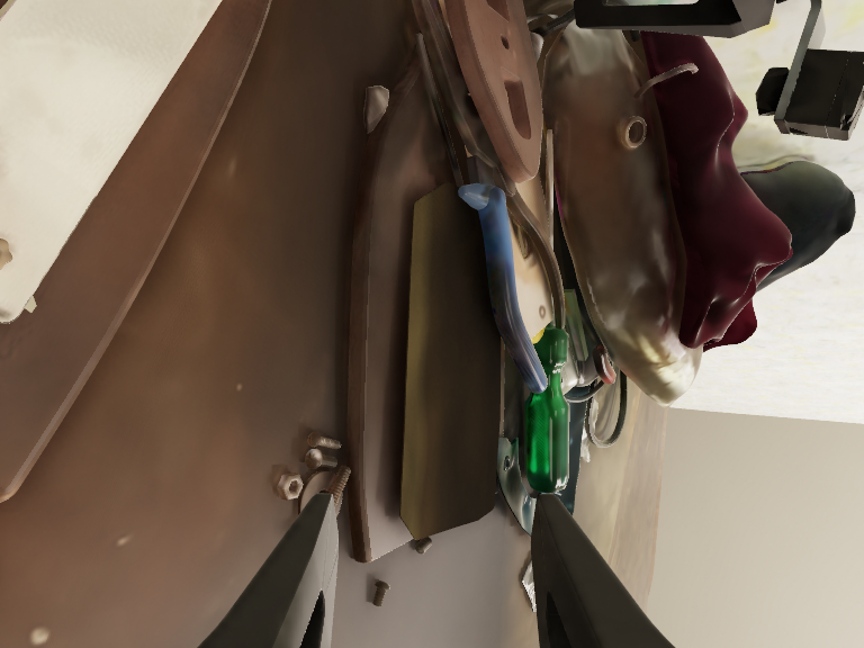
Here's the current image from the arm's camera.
1. Which way, and how far, should the hand shift sideways to be centered on the blue handled pliers @ (500, 187) (centimetres)? A rough figure will do.
right by 3 centimetres
2. Give the lateral move that would center the gripper on the maroon cloth @ (722, 309). Answer in centimetres. A rough figure will do.
right by 18 centimetres
3. How far in front of the tool tip does the maroon cloth @ (722, 309) sit along the gripper's axis, ignoring sideways offset (centimetres)? A rough figure will do.
24 centimetres
4. Estimate how far the spot at (725, 36) sits to the left or right of the gripper tips. Answer in centimetres. A rough figure will do.
right by 14 centimetres
